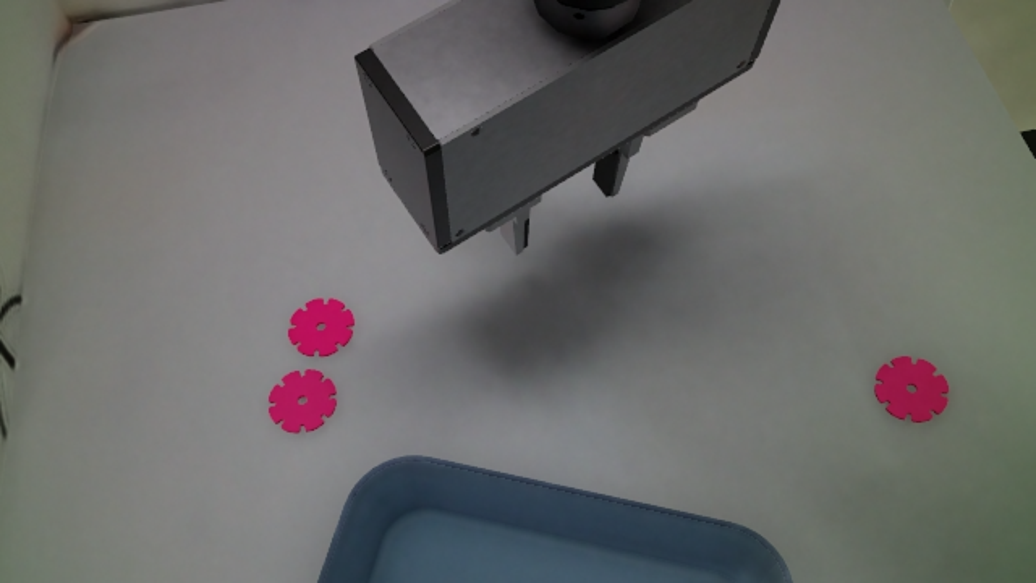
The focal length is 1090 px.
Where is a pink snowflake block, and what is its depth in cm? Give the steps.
Pixel: (920, 371)
Opposite edges: (882, 383), (941, 395)
Span in the image = √((941 - 882)² + (395 - 383)²) = 60 px
Physical span ≈ 2.7 cm
Depth = focal length × physical span / span in the image = 1090 × 2.7 / 60 = 49.0 cm
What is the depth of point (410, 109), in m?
0.343
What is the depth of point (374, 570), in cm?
47.9
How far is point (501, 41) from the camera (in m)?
0.353
